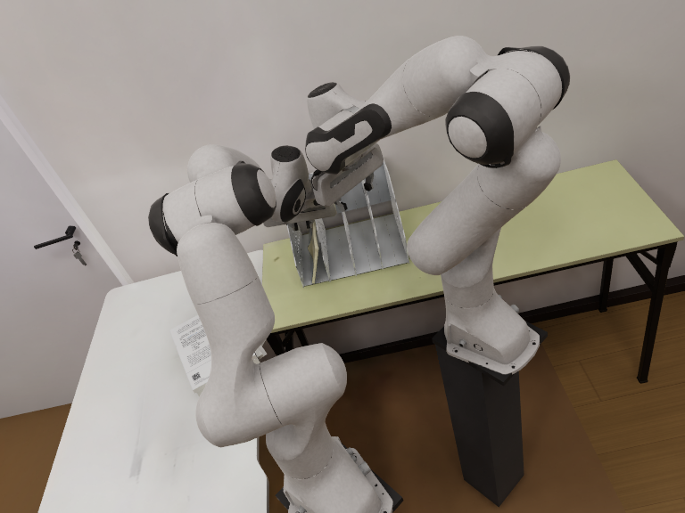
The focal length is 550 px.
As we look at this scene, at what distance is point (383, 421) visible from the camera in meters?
2.084

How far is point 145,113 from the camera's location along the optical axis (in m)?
1.540

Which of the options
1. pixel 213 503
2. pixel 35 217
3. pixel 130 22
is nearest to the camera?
pixel 213 503

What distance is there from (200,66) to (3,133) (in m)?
0.677

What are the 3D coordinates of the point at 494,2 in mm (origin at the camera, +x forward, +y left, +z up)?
(1423, -396, 664)

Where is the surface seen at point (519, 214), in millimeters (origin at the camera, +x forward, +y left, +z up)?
(1691, -549, 131)

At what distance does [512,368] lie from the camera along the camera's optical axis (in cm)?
120.7

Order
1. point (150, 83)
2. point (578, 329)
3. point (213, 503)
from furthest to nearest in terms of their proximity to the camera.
point (578, 329)
point (150, 83)
point (213, 503)

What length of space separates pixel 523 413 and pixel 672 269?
849 mm

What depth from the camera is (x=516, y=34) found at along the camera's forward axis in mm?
1483

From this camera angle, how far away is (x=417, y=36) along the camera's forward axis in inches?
57.65

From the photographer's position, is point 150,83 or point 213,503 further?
point 150,83

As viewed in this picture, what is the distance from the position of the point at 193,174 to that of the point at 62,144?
2.806 ft

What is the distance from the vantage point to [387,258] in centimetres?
167.4

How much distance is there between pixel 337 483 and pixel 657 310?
4.093ft

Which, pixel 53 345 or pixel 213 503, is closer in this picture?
pixel 213 503

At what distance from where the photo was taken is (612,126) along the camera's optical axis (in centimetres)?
169.8

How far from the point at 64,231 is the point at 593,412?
1.949 meters

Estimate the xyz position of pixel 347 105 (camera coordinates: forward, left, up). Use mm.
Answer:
(1116, -10, 309)

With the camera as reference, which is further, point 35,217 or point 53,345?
point 53,345

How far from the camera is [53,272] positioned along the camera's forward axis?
2.012 meters

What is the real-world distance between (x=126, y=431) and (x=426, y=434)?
1059 millimetres

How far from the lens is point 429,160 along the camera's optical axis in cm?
172.2
